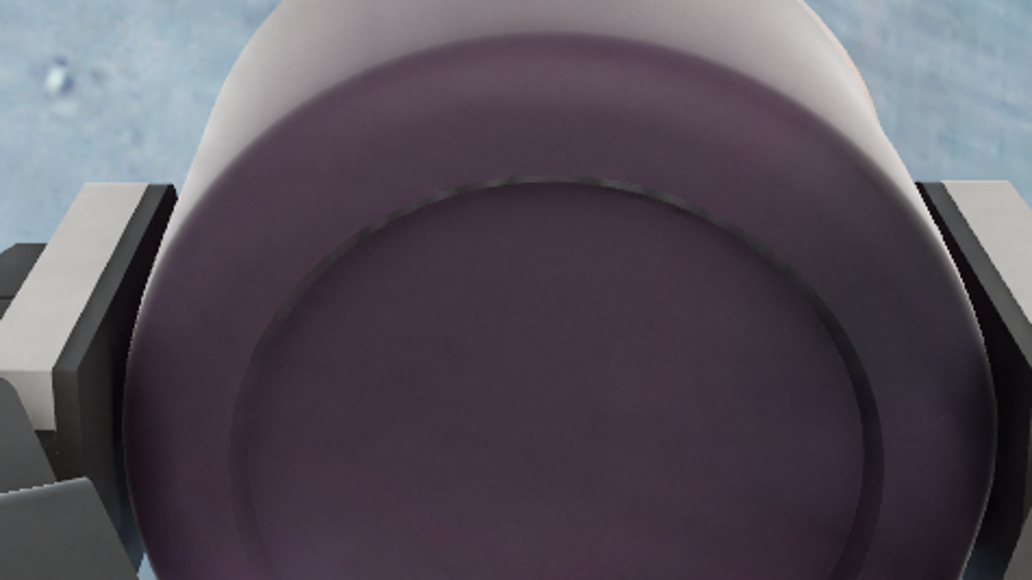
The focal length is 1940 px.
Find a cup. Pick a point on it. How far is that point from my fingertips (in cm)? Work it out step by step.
Where the fingertips would meet: at (539, 308), depth ≈ 15.3 cm
Cup: at (535, 431), depth ≈ 12.4 cm
Ahead = object depth − fingertip depth = 12.4 − 15.3 = -2.9 cm
Right of the fingertips ≈ -0.3 cm
Down from the fingertips ≈ 0.5 cm
Straight-line distance = √(ahead² + right² + down²) = √((-2.9)² + (-0.3)² + 0.5²) = 3.0 cm
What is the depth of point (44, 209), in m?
0.28
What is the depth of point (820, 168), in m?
0.12
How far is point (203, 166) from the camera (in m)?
0.13
